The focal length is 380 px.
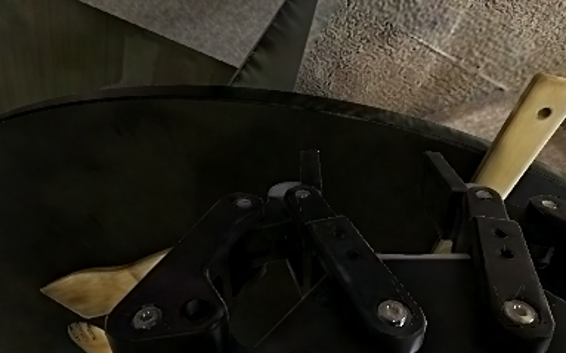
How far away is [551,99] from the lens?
181 mm

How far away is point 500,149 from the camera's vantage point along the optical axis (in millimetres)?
205

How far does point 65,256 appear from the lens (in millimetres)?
380

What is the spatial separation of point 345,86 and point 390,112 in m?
0.800

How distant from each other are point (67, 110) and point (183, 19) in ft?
2.660

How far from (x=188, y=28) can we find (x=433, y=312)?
3.427 feet

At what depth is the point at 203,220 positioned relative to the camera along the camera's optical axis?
11.2 centimetres

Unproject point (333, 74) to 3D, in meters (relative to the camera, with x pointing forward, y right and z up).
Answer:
(0.990, 0.139, 0.262)

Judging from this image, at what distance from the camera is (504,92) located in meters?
0.914

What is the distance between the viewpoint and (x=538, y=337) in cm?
6.6

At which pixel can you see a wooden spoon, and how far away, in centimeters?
(526, 138), 19.7 centimeters

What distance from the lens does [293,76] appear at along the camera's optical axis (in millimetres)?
423

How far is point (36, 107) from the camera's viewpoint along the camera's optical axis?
28.2 cm

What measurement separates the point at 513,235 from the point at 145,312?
89 mm

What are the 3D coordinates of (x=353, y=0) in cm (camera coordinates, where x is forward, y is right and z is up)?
(87.5, 16.9, 40.0)
